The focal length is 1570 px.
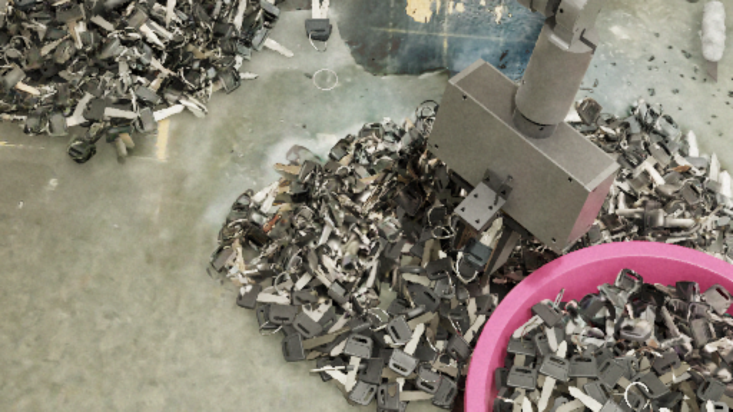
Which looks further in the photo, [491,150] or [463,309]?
[463,309]

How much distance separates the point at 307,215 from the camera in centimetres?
151.1

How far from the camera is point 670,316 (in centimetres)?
141.3

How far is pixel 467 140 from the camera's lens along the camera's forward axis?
1.282m

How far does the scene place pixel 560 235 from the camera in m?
1.262

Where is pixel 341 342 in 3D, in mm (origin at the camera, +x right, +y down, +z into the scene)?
(-23, 127, 1452)

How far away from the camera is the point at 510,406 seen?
1.365m

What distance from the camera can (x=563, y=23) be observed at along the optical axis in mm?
1144

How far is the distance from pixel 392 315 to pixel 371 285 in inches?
1.39

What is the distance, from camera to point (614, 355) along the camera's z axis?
4.602ft

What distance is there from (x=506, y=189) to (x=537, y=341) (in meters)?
0.174

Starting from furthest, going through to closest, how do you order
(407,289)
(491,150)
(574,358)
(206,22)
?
(206,22) → (407,289) → (574,358) → (491,150)

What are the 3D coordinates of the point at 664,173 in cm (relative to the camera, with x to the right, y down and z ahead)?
(29.7, -3.2, 155.7)

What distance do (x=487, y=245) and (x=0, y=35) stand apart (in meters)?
0.563

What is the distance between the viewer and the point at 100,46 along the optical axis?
1.561 meters

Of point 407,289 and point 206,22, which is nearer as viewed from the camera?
point 407,289

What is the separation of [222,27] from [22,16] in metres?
0.201

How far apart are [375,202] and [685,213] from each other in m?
0.302

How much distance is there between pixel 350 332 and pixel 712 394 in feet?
1.096

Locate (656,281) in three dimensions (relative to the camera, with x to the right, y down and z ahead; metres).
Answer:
(0.269, 0.070, 1.452)

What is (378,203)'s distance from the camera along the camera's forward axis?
1.530 m

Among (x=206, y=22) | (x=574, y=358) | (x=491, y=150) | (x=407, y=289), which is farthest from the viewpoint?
(x=206, y=22)

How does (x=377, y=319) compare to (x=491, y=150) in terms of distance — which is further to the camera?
(x=377, y=319)
